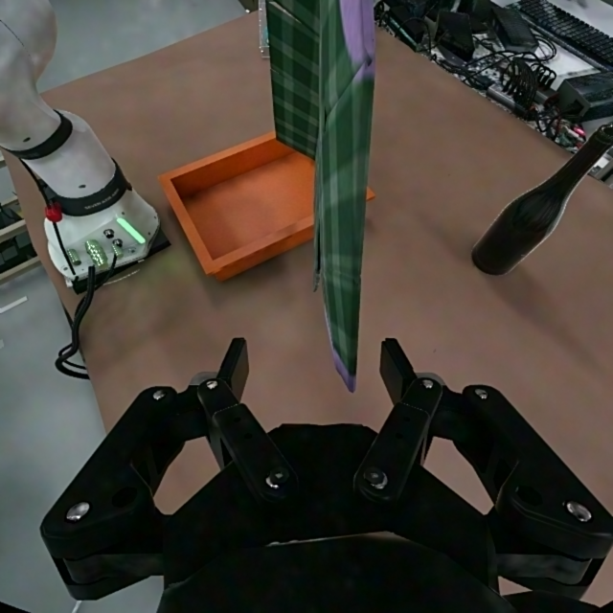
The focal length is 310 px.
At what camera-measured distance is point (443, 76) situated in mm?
932

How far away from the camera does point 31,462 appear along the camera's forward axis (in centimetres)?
116.6

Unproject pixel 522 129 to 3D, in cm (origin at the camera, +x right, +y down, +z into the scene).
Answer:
(56.9, -46.6, 82.9)

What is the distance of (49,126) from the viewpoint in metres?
0.43

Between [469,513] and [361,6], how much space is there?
163 mm

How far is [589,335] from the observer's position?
23.20 inches

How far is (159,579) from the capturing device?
101.6 cm

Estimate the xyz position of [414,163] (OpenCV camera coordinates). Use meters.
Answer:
(0.269, -0.357, 0.784)

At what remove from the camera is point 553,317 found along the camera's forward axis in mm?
606

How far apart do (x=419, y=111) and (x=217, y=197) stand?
603 mm

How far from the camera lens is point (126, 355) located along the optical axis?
0.59m

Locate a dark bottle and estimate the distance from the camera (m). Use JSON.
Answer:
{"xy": [540, 218], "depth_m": 0.503}

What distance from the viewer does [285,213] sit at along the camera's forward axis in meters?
0.72

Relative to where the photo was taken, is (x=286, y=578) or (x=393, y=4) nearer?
(x=286, y=578)

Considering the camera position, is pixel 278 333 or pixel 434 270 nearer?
pixel 278 333

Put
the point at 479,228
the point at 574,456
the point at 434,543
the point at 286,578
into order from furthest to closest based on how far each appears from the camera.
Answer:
the point at 479,228, the point at 574,456, the point at 434,543, the point at 286,578

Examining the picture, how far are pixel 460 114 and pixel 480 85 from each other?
143 millimetres

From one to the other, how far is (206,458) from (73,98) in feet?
3.54
